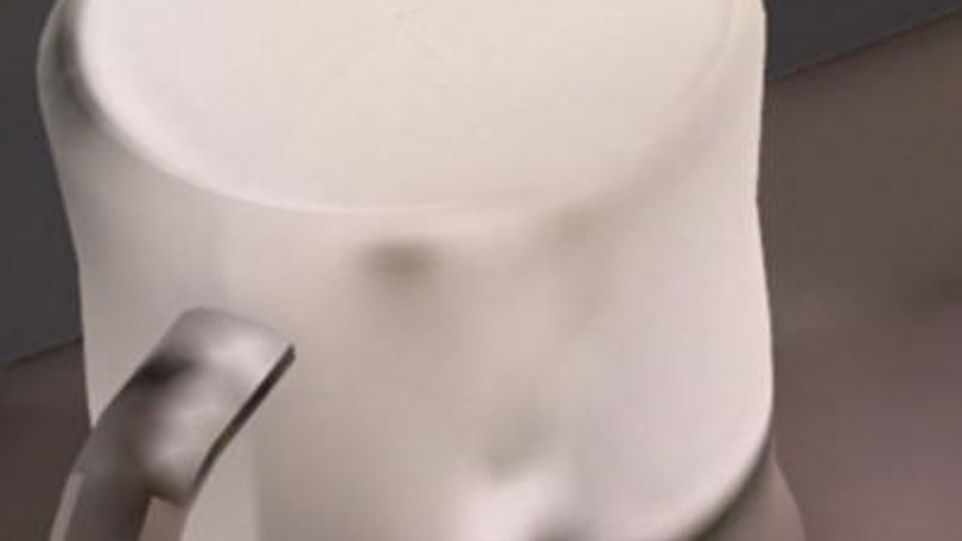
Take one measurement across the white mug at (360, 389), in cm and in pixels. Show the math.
Physical span ≈ 7.0 cm
Edge pixels: (88, 393), (772, 384)
Span in the image = √((772 − 88)² + (393 − 384)²) = 684 px
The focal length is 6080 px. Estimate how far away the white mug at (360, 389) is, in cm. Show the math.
Depth = focal length × physical span ÷ span in the image = 6080 × 7.0 ÷ 684 = 62.2 cm
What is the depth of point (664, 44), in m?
0.60
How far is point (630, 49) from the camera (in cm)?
60.1
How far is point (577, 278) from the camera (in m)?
0.59
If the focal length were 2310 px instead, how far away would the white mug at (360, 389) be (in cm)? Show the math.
Depth = focal length × physical span ÷ span in the image = 2310 × 7.0 ÷ 684 = 23.6 cm
